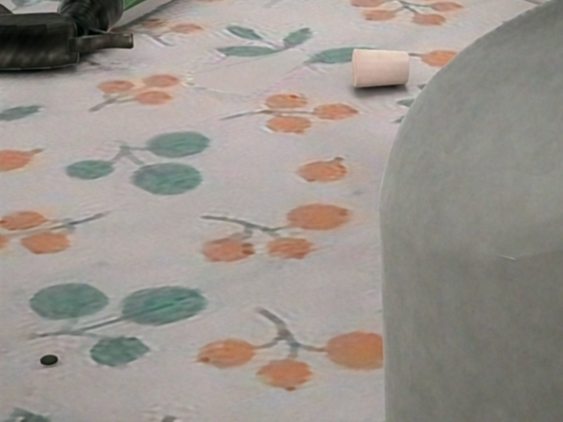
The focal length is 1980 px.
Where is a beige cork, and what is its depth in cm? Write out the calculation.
Pixel: (369, 66)
Opposite edges: (351, 67), (409, 67)
Size in the image = 409 − 351 = 58 px
Real size ≈ 3.0 cm
Depth = focal length × real size ÷ size in the image = 1980 × 3.0 ÷ 58 = 102.4 cm
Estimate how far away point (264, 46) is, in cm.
106.3
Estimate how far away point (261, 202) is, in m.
0.88
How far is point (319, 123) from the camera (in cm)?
95.9
